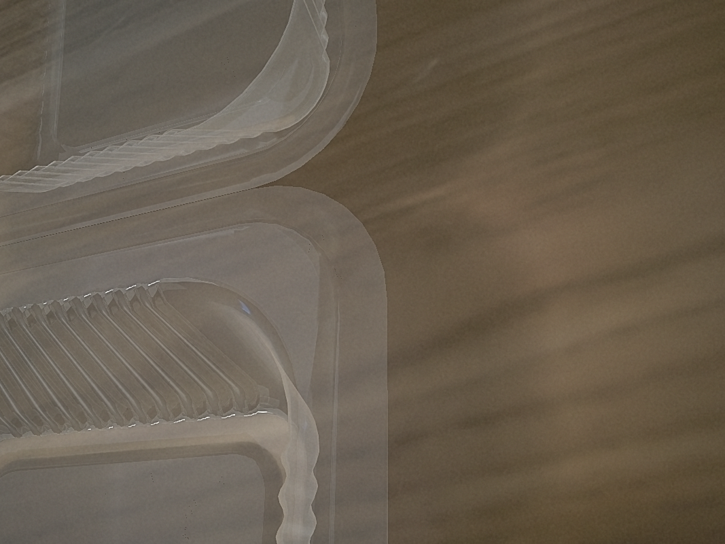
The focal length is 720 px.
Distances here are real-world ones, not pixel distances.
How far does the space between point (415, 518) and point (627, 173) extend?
0.232ft

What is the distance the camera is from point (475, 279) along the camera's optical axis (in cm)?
13.4

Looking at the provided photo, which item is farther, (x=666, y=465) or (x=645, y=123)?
(x=645, y=123)

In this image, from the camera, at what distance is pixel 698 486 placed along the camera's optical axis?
0.349 ft

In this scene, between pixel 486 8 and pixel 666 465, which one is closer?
pixel 666 465

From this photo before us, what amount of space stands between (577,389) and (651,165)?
0.140 ft

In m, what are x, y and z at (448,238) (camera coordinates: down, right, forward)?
(-0.006, 0.017, 0.139)

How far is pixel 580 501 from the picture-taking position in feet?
0.366

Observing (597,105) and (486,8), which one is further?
(486,8)

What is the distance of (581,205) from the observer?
0.430ft

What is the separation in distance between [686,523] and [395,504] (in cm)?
4.5

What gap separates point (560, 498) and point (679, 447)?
0.019 meters

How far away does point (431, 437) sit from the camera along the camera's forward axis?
0.125m

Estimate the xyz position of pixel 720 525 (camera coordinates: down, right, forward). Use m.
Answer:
(0.036, 0.051, 0.103)

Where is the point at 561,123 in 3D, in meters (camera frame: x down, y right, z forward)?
(-0.029, 0.038, 0.139)

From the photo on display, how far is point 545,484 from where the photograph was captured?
0.376ft

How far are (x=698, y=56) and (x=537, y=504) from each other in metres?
0.086

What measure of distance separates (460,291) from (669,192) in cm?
4.0

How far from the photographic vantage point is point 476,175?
0.142 m

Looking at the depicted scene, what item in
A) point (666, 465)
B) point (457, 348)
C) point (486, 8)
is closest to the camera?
point (666, 465)

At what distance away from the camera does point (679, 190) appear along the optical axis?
0.410 feet

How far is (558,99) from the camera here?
0.466 feet

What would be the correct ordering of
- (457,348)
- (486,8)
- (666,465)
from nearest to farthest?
(666,465), (457,348), (486,8)
